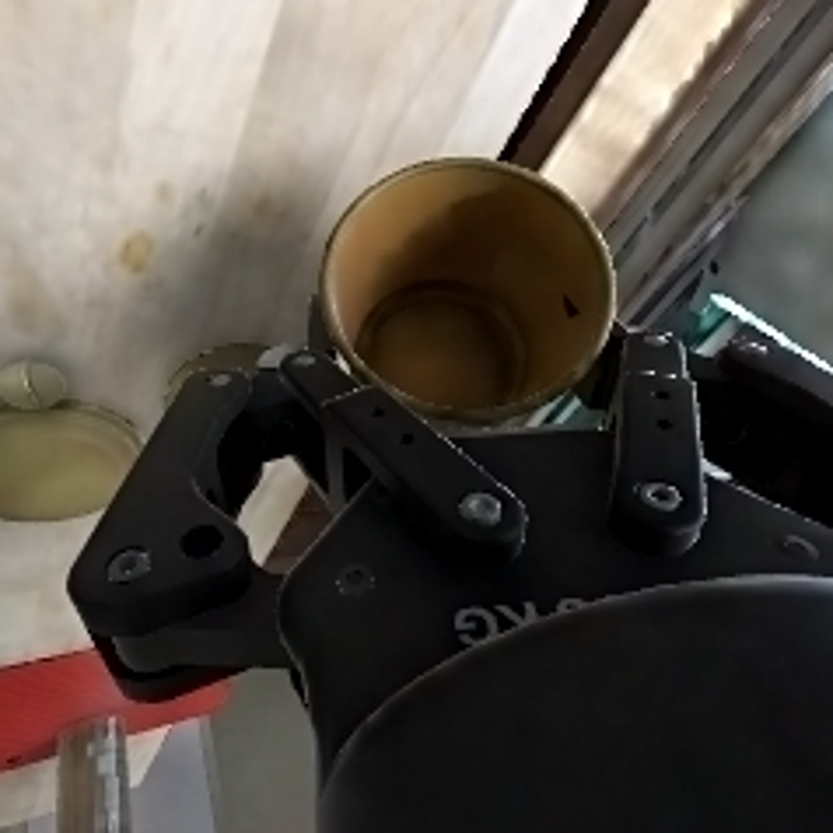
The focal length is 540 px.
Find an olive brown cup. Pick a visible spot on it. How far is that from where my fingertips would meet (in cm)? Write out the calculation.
Where the fingertips would meet: pixel (438, 308), depth ≈ 16.8 cm
Olive brown cup: pixel (456, 316), depth ≈ 18.9 cm
Forward = object depth − fingertip depth = 18.9 − 16.8 = 2.1 cm
Right of the fingertips ≈ 1.1 cm
Down from the fingertips ≈ -0.1 cm
Straight-line distance = √(forward² + right² + down²) = √(2.1² + 1.1² + (-0.1)²) = 2.4 cm
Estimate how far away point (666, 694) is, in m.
0.035
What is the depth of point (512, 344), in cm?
17.7
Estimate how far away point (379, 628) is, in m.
0.066
